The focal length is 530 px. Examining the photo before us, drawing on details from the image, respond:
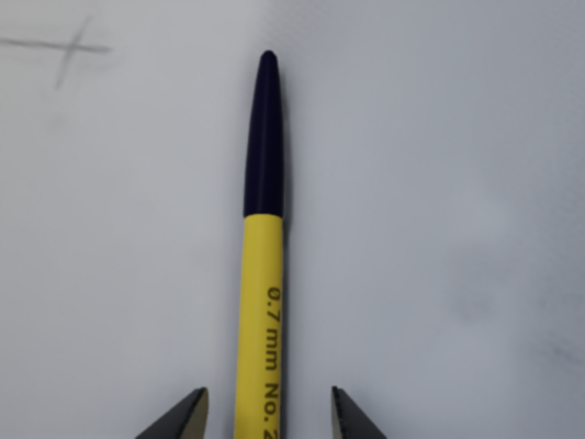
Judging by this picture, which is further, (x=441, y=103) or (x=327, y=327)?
(x=441, y=103)

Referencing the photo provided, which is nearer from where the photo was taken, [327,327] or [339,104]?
[327,327]

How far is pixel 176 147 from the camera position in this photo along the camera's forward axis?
0.153 meters

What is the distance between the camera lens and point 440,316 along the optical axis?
0.137 metres

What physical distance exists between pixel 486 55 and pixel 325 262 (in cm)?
8.3

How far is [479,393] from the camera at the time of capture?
0.432ft

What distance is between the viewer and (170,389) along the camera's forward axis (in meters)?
0.132

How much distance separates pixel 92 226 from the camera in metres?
0.145

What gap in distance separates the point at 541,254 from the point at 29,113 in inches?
5.96

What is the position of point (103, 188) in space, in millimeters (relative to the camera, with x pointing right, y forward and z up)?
(-53, 149, 9)

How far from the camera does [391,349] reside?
135 mm

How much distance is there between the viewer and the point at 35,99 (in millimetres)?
158

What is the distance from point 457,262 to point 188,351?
0.075m

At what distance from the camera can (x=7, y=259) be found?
142mm

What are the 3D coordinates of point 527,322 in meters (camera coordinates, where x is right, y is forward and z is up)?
(0.061, 0.137, -0.027)
